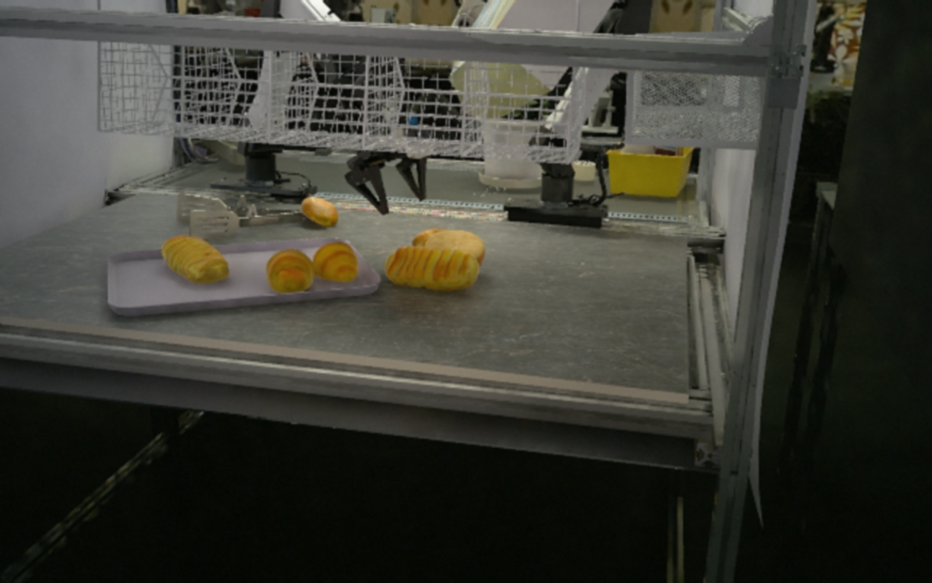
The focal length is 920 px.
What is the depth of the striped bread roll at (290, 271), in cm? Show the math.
Actual size ≈ 6.7 cm
Edges: (266, 271), (314, 271)
Size in the image = 314 − 266 = 48 px
Distance = focal length × actual size / size in the image = 920 × 6.7 / 48 = 128.4 cm
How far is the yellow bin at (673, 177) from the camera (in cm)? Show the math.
Actual size ≈ 8.8 cm
Edges: (650, 154), (651, 194)
Size in the image = √((651 − 650)² + (194 − 154)²) = 40 px
Distance = focal length × actual size / size in the image = 920 × 8.8 / 40 = 202.4 cm
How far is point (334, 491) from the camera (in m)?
2.26
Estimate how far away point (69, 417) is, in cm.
259.8
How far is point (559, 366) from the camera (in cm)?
111.6
